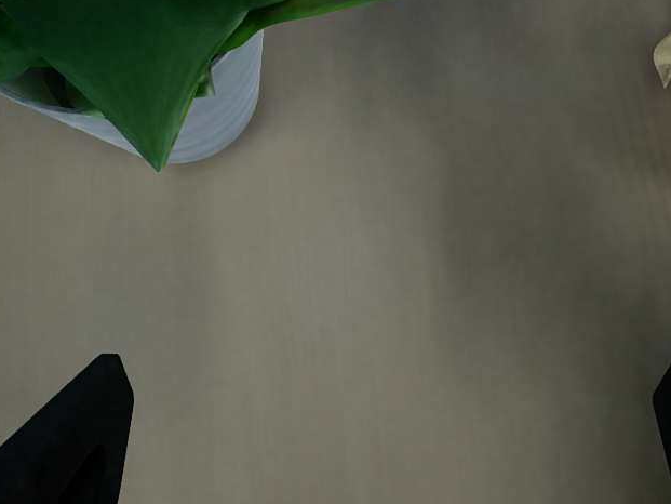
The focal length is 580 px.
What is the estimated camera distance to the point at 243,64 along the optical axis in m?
0.209

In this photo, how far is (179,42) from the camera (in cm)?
14.5

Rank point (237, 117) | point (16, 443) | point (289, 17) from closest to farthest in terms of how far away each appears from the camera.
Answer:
point (16, 443) < point (289, 17) < point (237, 117)

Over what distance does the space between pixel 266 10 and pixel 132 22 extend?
1.83 inches

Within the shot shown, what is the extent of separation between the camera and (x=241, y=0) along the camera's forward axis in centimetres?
15.5

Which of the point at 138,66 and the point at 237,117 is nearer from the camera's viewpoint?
the point at 138,66

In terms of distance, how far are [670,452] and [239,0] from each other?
0.471ft

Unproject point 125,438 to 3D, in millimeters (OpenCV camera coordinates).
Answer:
(-39, 34, 108)

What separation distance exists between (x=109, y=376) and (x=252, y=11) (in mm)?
125

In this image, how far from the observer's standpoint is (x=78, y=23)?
14.0 cm

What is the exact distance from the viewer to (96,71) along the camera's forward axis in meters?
0.134

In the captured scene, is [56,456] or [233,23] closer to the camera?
[56,456]

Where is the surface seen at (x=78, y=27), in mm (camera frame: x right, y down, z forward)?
(-61, -53, 139)

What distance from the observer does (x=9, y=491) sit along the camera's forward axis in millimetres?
71

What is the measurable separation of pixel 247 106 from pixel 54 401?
0.191 meters

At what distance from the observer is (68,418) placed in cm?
8.5

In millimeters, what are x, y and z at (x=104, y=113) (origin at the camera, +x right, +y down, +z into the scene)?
(-51, -31, 129)

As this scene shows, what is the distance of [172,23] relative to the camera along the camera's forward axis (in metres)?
0.148

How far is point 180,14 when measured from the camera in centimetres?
15.0

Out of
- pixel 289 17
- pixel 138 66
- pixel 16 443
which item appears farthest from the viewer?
pixel 289 17

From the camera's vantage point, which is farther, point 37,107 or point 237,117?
point 237,117

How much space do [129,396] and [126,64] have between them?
78 millimetres

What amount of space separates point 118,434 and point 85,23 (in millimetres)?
97
